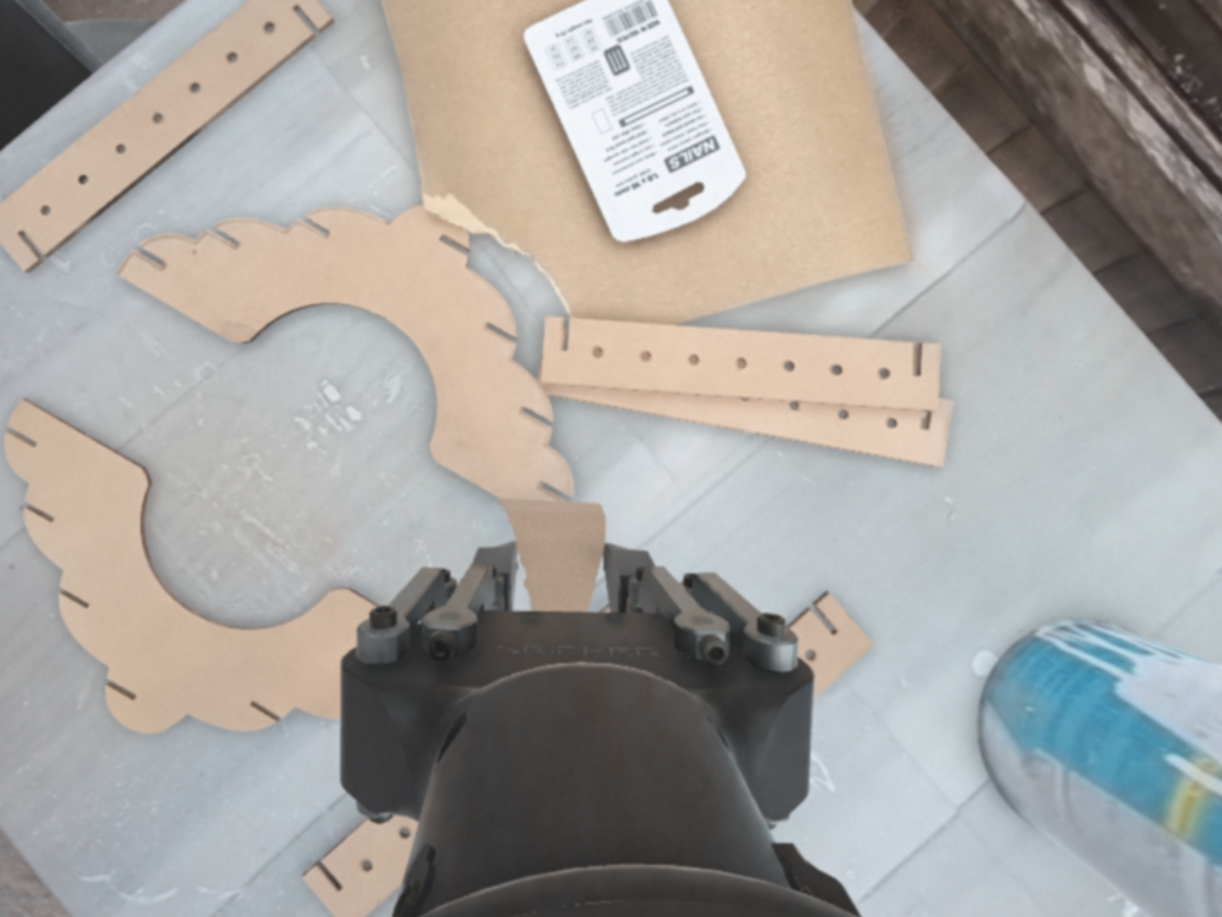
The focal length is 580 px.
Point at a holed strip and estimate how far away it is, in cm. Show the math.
Pixel: (71, 204)
Edge pixels: (135, 92), (180, 147)
Size in the image = √((180 - 135)² + (147 - 92)²) = 71 px
Physical size ≈ 3.6 cm
Depth = focal length · physical size / size in the image = 580 · 3.6 / 71 = 29.4 cm
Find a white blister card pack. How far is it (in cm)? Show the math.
Pixel: (643, 68)
Edge pixels: (587, 0), (687, 222)
Size in the image = √((687 - 587)² + (222 - 0)²) = 243 px
Physical size ≈ 12.1 cm
Depth = focal length · physical size / size in the image = 580 · 12.1 / 243 = 28.9 cm
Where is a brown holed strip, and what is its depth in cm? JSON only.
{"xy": [812, 426], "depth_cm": 28.6}
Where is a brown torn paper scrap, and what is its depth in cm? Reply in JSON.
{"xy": [575, 529], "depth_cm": 21.9}
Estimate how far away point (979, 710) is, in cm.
28.4
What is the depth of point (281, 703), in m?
0.28
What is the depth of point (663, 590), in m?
0.14
